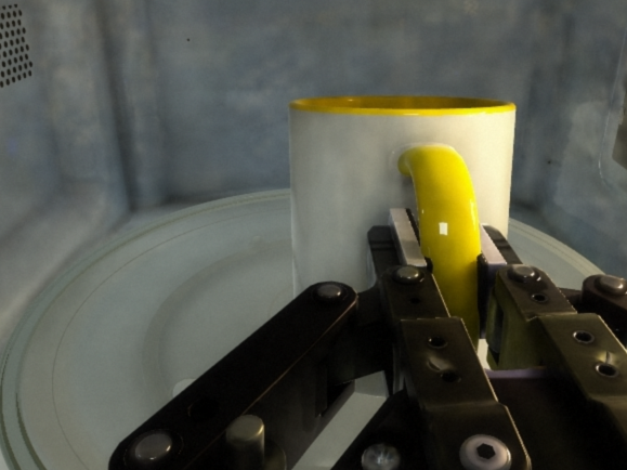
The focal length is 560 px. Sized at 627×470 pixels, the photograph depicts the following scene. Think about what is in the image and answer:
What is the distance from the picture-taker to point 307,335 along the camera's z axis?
0.352 ft

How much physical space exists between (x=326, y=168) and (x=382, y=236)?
3.3 centimetres

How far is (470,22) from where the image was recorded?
1.090 feet

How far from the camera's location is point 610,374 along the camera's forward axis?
0.09m

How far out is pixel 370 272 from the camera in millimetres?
148

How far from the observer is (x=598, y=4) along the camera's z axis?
0.28 meters

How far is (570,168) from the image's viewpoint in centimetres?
32.0

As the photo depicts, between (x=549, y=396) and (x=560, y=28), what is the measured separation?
299mm

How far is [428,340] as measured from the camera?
95 mm

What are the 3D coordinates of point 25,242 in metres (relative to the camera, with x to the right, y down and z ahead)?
(-0.134, 0.002, 0.281)

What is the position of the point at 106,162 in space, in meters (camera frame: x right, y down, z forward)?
(-0.120, -0.044, 0.343)

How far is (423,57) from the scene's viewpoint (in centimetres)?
34.3

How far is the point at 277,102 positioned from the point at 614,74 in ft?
0.65

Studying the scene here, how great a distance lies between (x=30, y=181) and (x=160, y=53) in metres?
0.11

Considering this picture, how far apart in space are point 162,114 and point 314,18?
4.52 inches

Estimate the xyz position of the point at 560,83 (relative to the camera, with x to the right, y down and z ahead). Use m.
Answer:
(0.156, -0.095, 0.331)

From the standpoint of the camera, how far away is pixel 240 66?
35.1 cm
